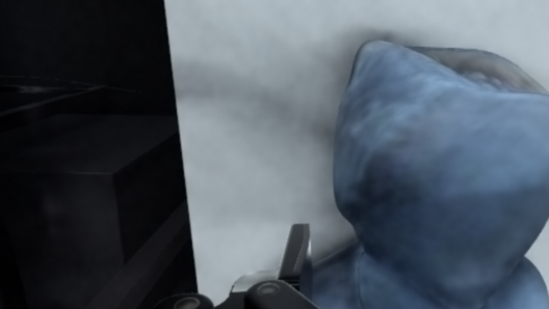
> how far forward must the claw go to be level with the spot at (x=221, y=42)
I'd say 1.8 centimetres.
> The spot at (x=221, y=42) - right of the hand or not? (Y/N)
N
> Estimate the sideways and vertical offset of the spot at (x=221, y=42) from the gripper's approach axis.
Go 7.8 centimetres left and 6.7 centimetres up.
